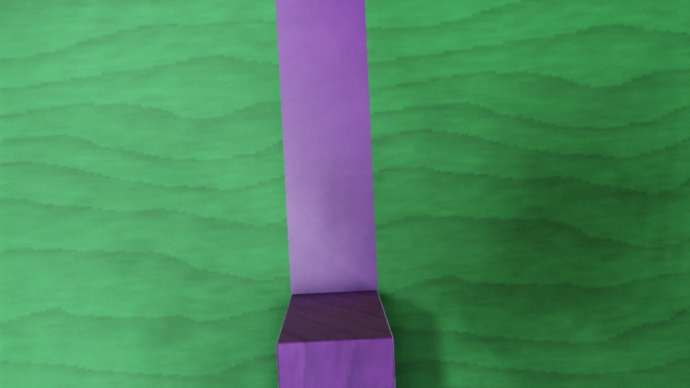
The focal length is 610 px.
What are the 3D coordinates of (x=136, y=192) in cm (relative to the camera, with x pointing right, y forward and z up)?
(-3.3, 9.6, 0.0)

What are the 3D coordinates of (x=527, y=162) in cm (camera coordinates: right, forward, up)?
(2.9, 9.7, 0.5)

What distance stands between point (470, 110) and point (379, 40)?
1.8cm

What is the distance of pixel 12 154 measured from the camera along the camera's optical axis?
0.313 ft

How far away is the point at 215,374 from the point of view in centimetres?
9.8

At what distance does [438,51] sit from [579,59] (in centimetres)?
2.3

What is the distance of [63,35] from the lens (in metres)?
0.095

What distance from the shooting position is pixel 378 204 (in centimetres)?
9.7

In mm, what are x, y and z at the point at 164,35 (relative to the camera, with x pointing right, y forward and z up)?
(-28, 95, 25)

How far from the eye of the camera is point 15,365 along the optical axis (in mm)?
97

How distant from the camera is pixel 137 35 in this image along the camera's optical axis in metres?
0.095

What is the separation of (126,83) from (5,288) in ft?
0.125

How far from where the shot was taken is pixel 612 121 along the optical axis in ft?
0.318

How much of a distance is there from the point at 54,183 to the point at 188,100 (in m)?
0.025

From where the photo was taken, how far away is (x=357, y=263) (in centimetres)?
9.8

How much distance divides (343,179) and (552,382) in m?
0.048

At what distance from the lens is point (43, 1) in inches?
3.71
